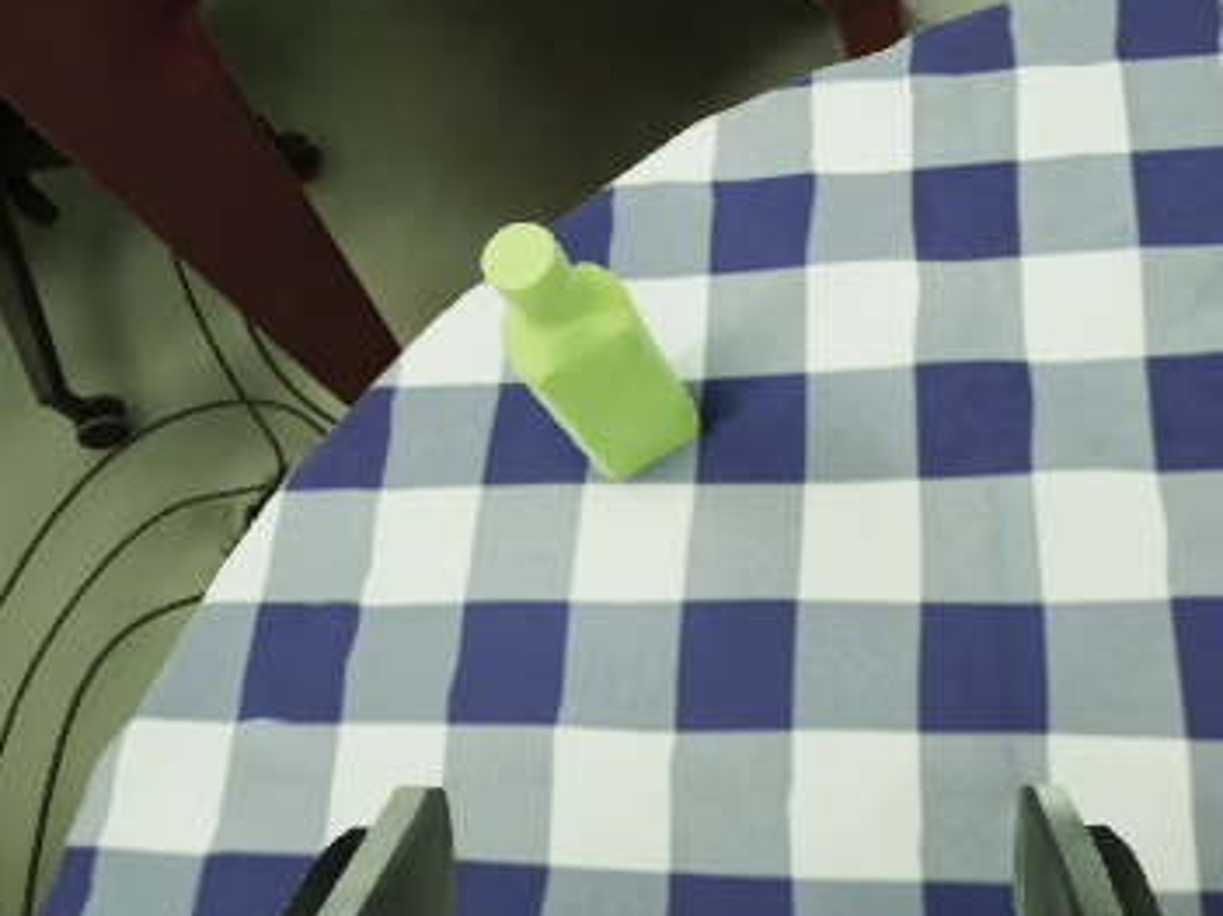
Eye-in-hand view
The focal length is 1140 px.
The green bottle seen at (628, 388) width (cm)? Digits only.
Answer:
4.1
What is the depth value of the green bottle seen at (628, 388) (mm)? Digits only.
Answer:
369
